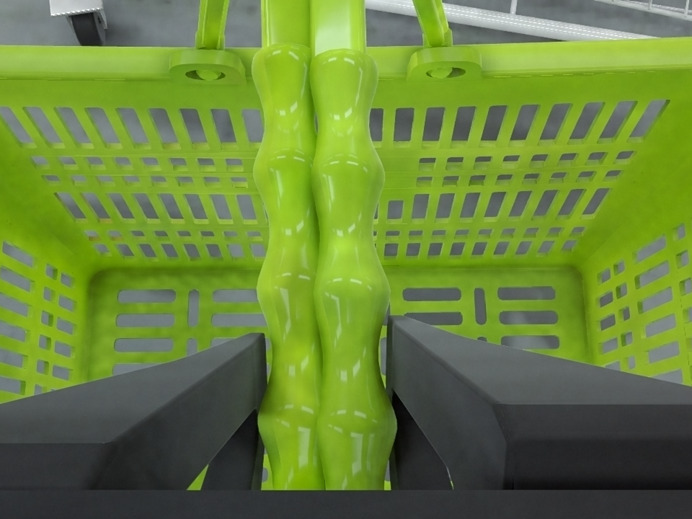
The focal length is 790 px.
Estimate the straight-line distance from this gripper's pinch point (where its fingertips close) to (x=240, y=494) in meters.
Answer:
0.082

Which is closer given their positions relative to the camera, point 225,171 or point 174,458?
point 174,458

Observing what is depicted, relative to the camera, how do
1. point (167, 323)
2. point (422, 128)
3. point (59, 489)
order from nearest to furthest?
point (59, 489)
point (422, 128)
point (167, 323)

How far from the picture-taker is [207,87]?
28.8 centimetres

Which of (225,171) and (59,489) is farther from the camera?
(225,171)

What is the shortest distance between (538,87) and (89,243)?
0.246m

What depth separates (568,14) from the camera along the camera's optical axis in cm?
70.1

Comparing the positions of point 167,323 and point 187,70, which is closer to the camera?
point 187,70

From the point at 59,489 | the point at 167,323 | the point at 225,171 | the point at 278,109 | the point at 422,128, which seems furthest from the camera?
the point at 167,323

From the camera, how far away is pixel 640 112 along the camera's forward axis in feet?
1.007

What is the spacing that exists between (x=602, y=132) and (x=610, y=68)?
1.353 feet

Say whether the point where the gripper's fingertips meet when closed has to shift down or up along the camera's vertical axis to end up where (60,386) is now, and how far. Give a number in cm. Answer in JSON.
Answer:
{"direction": "down", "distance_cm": 4.9}

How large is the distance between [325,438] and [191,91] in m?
0.209

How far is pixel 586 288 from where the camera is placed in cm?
43.9

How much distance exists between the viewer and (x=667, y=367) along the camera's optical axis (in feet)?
1.153

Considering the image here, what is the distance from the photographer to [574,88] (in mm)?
291

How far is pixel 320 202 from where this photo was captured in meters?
0.118

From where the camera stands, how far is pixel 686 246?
1.110ft

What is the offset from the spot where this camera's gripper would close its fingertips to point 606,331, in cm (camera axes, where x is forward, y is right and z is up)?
(28.2, 13.9, -2.1)

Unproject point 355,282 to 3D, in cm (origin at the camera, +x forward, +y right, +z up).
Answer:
(11.1, 0.1, -0.3)

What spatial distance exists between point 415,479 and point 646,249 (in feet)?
1.936

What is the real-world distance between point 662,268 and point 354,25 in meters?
0.581

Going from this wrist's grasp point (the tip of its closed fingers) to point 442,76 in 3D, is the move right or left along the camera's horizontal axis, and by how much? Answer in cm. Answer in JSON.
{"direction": "right", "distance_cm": 3.7}

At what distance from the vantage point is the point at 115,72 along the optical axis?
282 millimetres

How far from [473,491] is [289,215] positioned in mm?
74

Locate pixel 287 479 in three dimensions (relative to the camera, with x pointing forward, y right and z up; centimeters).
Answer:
(10.8, -0.8, -3.0)

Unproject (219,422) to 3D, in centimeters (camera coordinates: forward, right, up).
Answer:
(8.9, -1.4, -1.8)
